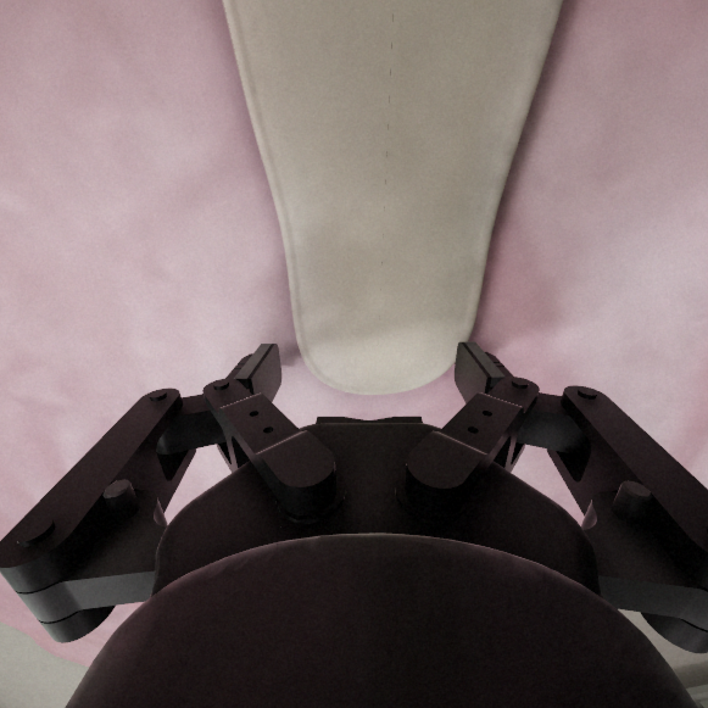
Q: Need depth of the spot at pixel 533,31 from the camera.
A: roughly 9.7 centimeters
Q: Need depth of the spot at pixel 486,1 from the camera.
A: roughly 9.5 centimeters
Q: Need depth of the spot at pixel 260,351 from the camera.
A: roughly 13.6 centimeters
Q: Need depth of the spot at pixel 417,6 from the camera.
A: roughly 9.6 centimeters
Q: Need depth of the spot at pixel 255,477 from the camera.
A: roughly 7.1 centimeters
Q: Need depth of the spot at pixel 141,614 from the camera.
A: roughly 3.1 centimeters
